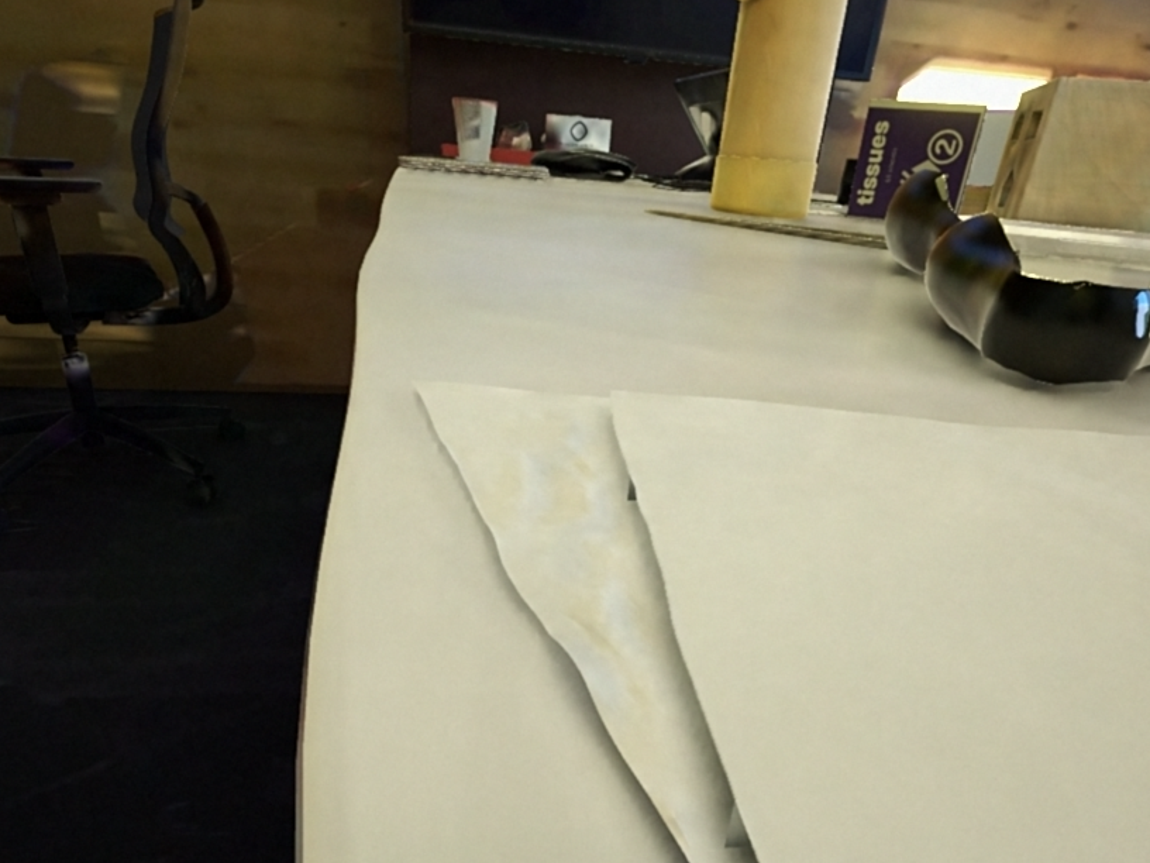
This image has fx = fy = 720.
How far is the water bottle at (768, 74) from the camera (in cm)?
63.4
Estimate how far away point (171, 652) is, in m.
1.19
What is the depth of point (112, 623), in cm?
124.4
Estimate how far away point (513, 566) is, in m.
0.06
